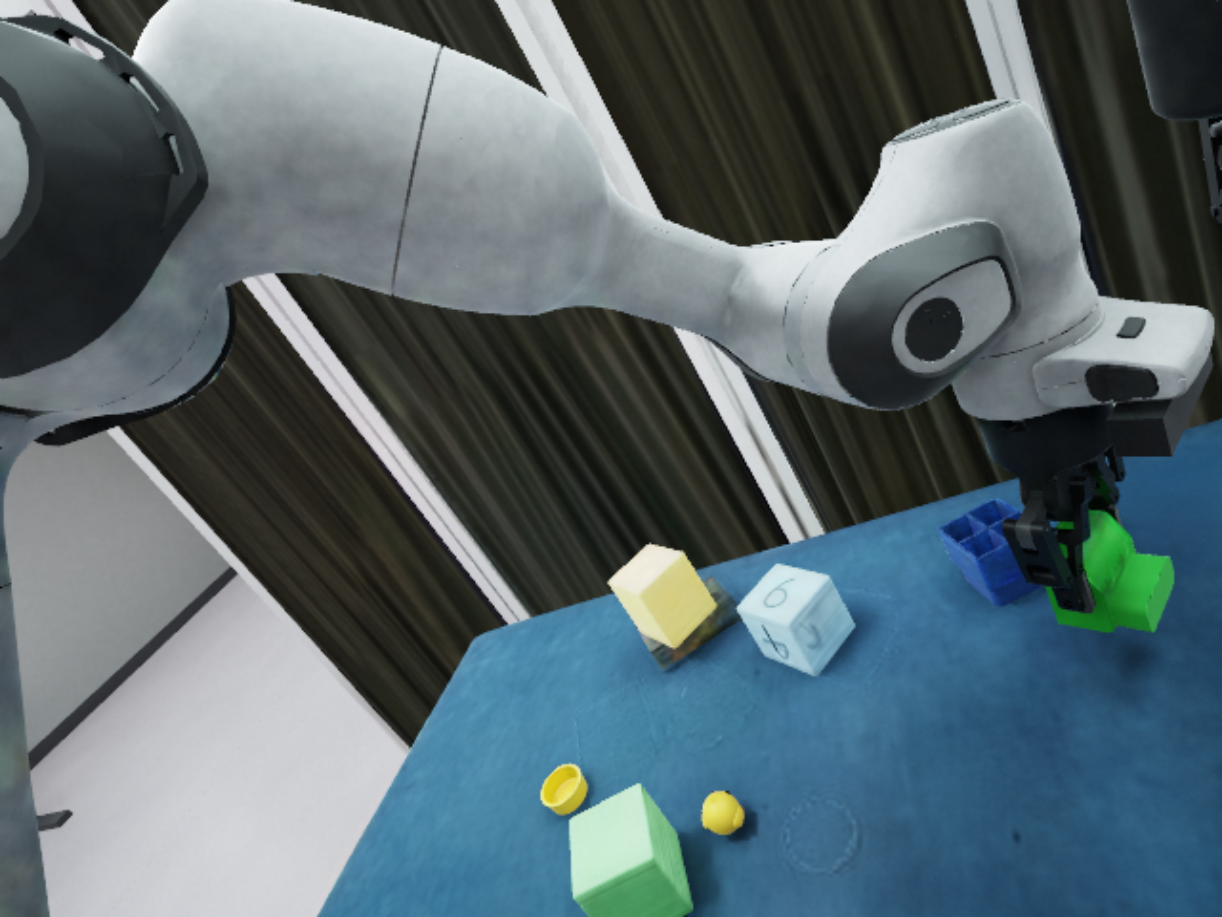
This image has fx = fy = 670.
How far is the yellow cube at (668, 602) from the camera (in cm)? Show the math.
True size ≈ 10.3 cm
Opposite edges: (637, 556), (689, 634)
Size in the image = √((689 − 637)² + (634 − 556)²) = 94 px
Depth = focal length × true size / size in the image = 670 × 10.3 / 94 = 73.4 cm
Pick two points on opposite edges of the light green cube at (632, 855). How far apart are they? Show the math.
True size ≈ 9.4 cm
Opposite edges: (571, 867), (679, 846)
Size in the image = √((679 − 571)² + (867 − 846)²) = 110 px
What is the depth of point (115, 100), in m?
0.20
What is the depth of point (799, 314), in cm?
37.8
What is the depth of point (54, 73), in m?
0.19
